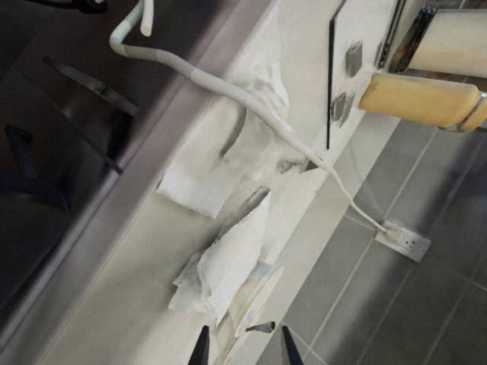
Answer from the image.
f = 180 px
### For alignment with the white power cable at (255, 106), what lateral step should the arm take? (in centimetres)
0.7 centimetres to the right

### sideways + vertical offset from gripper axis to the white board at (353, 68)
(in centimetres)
16.1 centimetres to the right, 21.4 centimetres up

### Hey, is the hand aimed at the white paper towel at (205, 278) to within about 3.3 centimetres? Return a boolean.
false

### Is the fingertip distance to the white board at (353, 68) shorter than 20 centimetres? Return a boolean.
false

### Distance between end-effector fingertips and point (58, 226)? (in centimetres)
~13.9 centimetres

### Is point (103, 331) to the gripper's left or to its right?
left

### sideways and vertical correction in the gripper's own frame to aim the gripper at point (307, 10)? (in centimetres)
5.2 centimetres to the right, 21.2 centimetres up

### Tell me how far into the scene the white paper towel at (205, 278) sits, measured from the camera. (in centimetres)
~19.2 centimetres

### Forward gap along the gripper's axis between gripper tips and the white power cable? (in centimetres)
~4.5 centimetres

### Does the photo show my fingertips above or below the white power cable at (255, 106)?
below

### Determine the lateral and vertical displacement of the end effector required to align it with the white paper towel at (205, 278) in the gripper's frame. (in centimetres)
4.2 centimetres to the left, 3.9 centimetres down

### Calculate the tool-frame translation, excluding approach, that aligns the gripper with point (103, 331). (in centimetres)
11.1 centimetres to the left, 4.3 centimetres down

